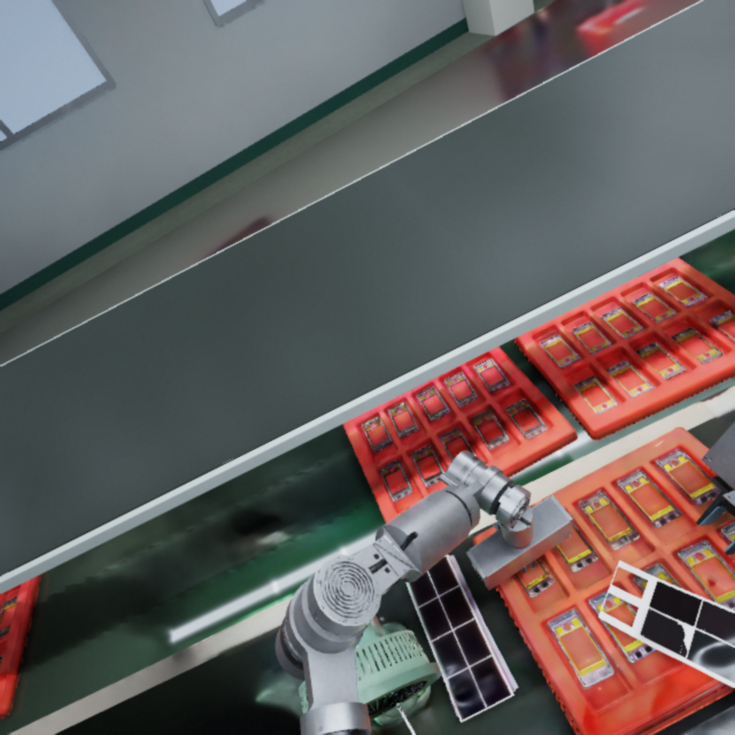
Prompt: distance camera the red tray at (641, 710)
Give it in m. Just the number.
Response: 0.678

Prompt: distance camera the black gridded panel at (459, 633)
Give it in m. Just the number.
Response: 0.855

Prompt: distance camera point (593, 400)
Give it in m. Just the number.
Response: 1.064

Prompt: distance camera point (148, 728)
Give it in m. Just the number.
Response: 0.958

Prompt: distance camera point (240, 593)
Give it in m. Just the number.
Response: 1.085

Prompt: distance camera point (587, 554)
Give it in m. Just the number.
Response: 0.838

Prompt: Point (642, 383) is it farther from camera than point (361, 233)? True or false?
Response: True.

